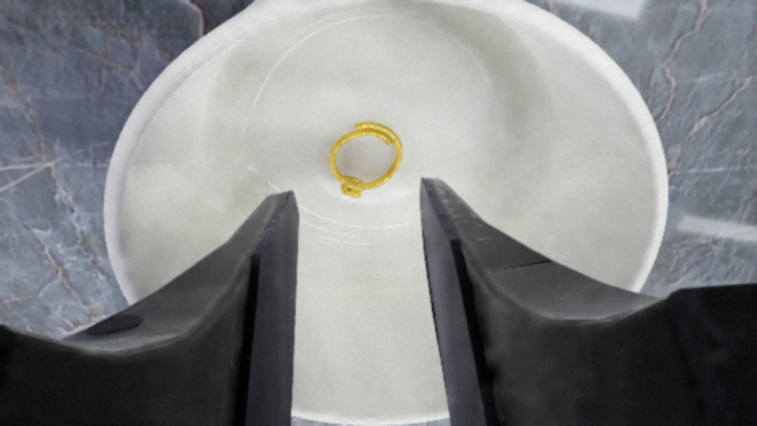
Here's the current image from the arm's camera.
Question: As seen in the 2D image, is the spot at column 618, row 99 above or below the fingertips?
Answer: The spot at column 618, row 99 appears above the fingertips in the 2D image.

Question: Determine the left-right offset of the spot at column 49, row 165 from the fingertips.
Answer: Just about 0.09 m to the left.

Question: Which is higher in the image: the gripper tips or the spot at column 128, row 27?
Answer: In the image, the spot at column 128, row 27 appears higher than the gripper tips.

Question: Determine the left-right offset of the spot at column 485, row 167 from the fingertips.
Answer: Just about 0.04 m to the right.

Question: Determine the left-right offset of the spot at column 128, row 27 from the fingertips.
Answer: Just about 0.06 m to the left.

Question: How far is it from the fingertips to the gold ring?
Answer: It measures 0.04 m.

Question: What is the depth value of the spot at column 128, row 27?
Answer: Maybe 0.16 m.

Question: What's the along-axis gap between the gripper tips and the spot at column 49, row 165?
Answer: Roughly 0.03 m.

